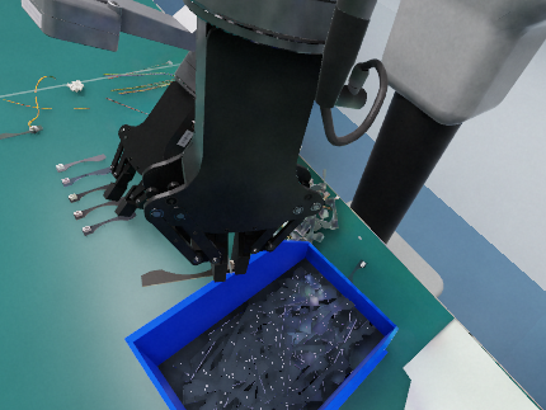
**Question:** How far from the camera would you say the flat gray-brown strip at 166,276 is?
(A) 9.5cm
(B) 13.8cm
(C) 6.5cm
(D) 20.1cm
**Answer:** D

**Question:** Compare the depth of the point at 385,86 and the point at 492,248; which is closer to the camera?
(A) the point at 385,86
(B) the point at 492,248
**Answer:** A

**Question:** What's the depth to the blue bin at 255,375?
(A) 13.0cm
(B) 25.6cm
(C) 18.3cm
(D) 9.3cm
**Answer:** B

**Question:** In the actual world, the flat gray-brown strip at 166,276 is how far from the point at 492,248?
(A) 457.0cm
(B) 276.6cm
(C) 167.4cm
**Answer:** C

